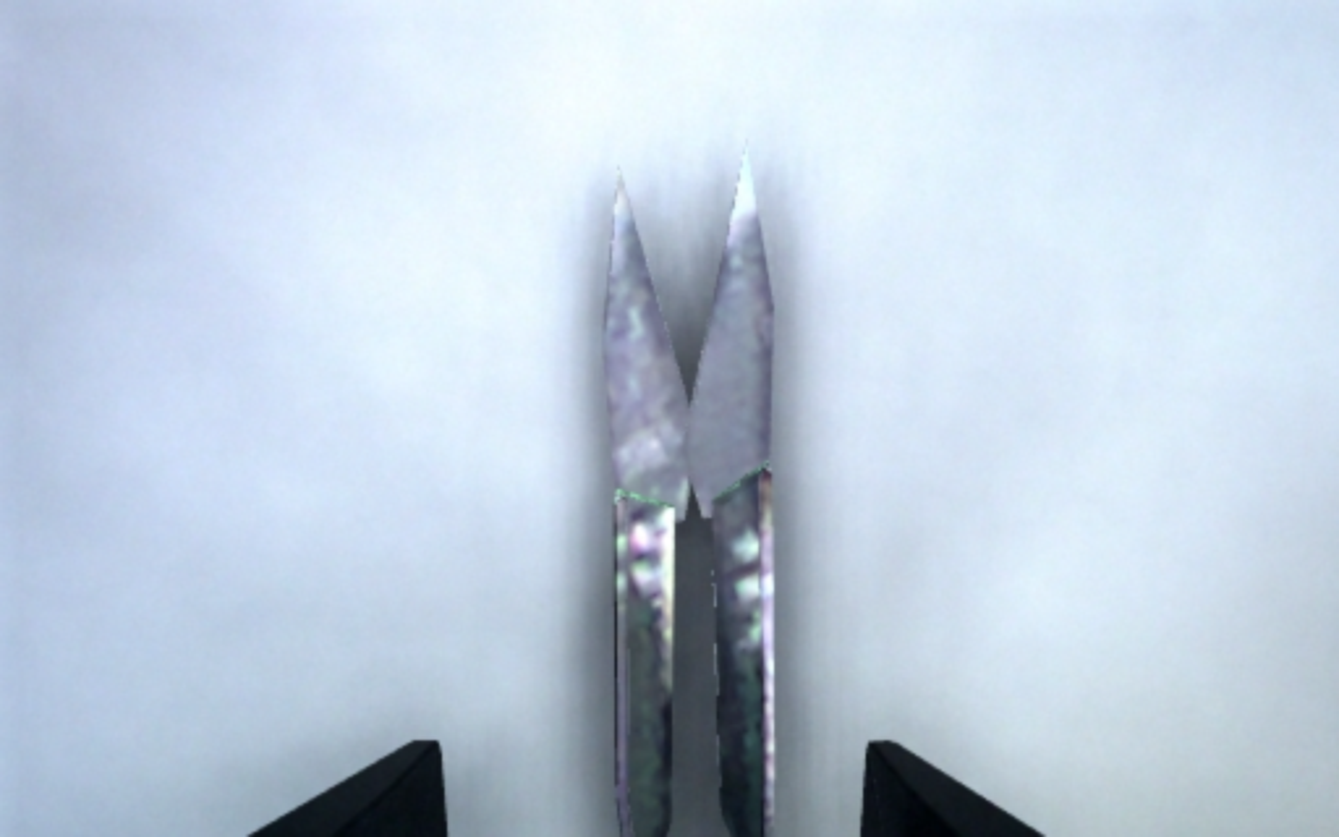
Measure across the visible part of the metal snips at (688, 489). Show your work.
Physical size: about 1.9 cm
Endpoints: (615, 489), (771, 489)
Size in pixels = 771 - 615 = 156 px
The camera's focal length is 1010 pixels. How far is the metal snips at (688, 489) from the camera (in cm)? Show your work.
Distance = focal length * physical size / size in pixels = 1010 * 1.9 / 156 = 12.3 cm
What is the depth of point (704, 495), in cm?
11.9
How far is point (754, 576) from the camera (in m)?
0.118
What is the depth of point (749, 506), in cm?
11.7
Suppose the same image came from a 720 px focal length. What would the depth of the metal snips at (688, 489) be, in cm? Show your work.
Distance = focal length * physical size / size in pixels = 720 * 1.9 / 156 = 8.8 cm
